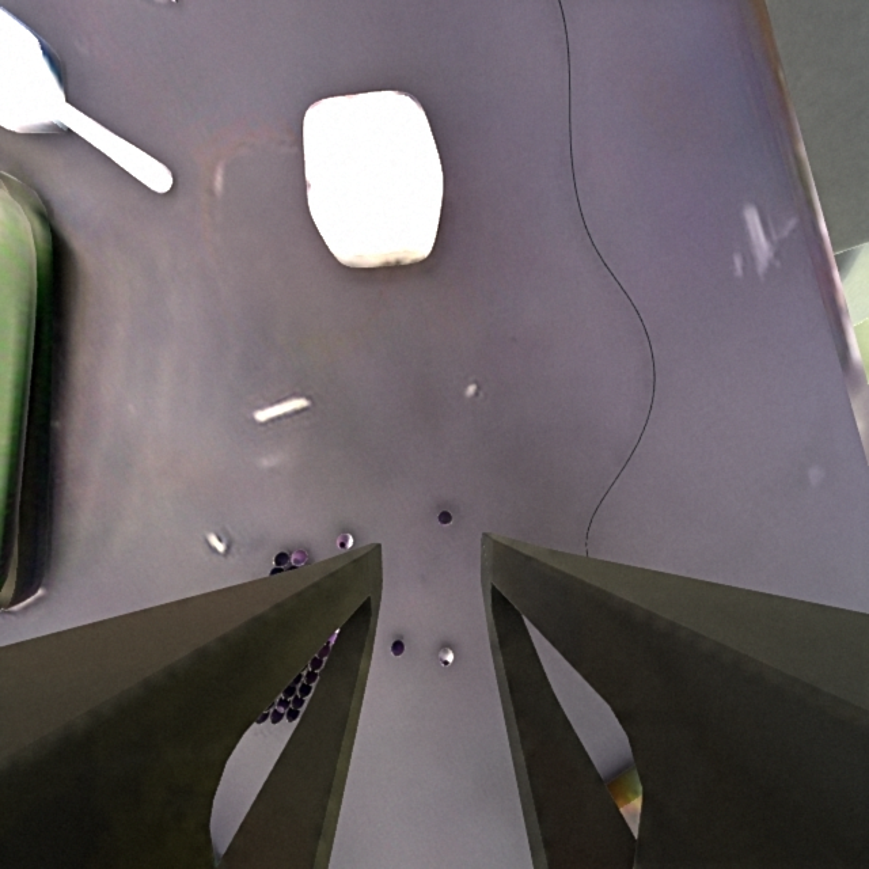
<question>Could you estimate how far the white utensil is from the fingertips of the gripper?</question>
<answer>18.9 cm</answer>
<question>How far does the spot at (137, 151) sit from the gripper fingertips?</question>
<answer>16.2 cm</answer>
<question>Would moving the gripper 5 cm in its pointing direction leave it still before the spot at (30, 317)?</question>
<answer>nope</answer>
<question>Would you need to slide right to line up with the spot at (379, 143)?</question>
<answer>nope</answer>
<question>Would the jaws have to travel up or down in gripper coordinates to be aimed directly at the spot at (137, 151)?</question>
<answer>up</answer>
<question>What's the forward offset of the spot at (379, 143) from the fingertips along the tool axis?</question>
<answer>2.8 cm</answer>
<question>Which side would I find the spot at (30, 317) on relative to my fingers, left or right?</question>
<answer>left</answer>
